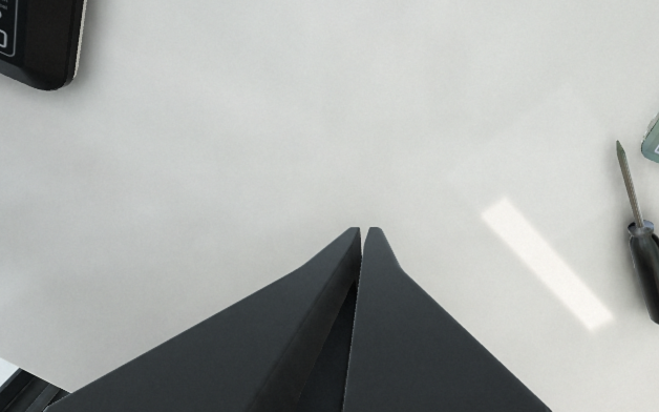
The real-world distance between the black screwdriver at 647,276 and the spot at 476,169 is approximately eight centimetres.
Between the spot at 636,45 and the black screwdriver at 647,276, the one more in the foreground is the spot at 636,45.
Along the camera's viewing axis, the spot at 476,169 is fourteen centimetres out.
Along the camera's viewing axis, the spot at 144,403 is four centimetres out.
The distance from the camera to the spot at 554,378 comes out to nineteen centimetres.
In this image, the depth of the spot at 23,37 is roughly thirteen centimetres.
Measured from the camera, the spot at 326,297 is seven centimetres away.
The distance from the camera to the spot at 636,57 comes out to eleven centimetres.
